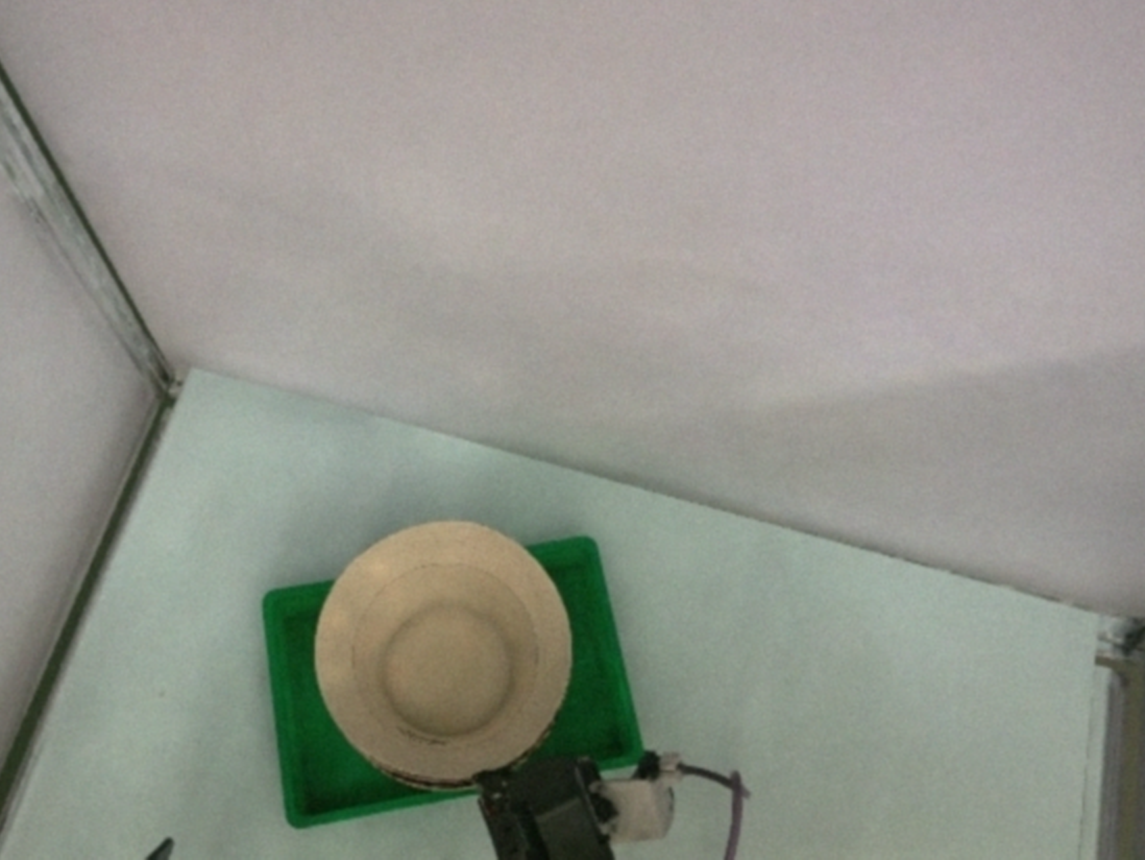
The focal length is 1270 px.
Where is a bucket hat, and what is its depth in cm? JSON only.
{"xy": [449, 625], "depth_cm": 134.3}
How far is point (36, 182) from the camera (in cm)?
110.2
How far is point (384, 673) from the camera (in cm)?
132.2
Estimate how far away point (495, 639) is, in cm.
133.7
